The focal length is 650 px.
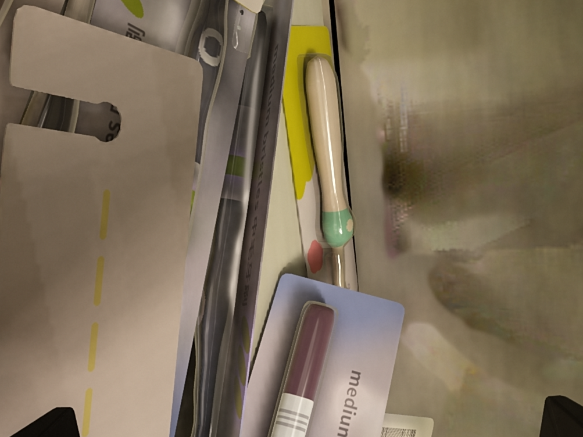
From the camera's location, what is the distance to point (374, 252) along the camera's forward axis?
13.34 inches

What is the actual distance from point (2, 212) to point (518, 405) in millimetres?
264

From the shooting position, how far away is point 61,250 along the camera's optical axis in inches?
5.79

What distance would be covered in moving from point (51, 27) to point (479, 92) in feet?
0.69

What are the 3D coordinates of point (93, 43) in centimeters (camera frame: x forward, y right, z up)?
(14.8, -4.5, 4.0)

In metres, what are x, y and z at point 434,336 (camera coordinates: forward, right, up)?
(0.330, 0.073, -0.060)

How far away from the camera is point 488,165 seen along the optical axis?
301 millimetres

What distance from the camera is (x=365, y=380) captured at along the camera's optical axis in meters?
0.26

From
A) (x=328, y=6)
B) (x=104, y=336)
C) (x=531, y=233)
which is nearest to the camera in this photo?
(x=104, y=336)

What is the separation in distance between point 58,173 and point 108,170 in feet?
0.04

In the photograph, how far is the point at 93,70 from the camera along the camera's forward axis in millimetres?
149

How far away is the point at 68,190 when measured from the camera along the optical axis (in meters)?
0.15

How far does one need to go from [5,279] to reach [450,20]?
0.763ft

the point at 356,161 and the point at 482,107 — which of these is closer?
the point at 482,107

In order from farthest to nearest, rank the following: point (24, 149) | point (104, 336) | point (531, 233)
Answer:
1. point (531, 233)
2. point (104, 336)
3. point (24, 149)

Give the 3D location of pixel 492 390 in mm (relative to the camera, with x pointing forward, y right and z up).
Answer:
(320, 99, -84)

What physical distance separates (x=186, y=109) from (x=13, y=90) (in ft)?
0.14

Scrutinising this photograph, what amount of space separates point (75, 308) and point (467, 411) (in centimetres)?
23.8

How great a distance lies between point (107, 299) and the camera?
15.9cm

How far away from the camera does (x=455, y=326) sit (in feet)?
1.06

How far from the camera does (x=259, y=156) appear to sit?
21.8 cm

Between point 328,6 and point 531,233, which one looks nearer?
point 531,233

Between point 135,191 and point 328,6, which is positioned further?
point 328,6
